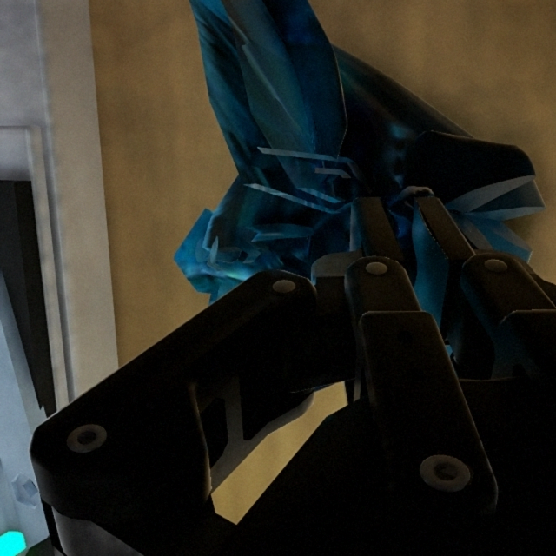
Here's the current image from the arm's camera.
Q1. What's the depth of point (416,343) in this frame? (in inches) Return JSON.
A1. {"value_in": 3.7}

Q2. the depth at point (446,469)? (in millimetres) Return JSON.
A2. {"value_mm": 73}

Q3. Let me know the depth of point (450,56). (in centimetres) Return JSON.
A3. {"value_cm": 22.9}

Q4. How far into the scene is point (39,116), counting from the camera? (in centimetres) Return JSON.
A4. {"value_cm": 26.7}

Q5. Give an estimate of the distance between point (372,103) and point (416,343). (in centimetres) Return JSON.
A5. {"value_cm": 11.4}

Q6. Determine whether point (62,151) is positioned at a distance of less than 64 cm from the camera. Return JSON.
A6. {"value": true}

